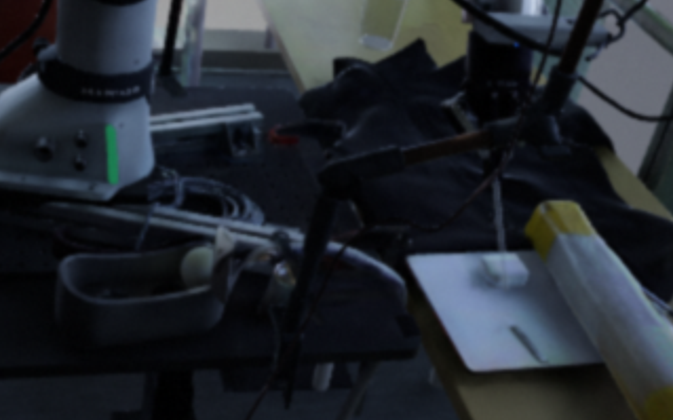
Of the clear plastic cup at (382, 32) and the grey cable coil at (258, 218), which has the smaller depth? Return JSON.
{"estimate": "grey cable coil"}
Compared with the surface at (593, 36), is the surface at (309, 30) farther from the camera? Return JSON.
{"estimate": true}
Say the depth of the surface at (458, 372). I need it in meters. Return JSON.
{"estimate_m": 1.2}
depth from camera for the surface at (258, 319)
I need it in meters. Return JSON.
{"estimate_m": 1.2}
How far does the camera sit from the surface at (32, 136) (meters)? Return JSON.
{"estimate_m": 1.2}
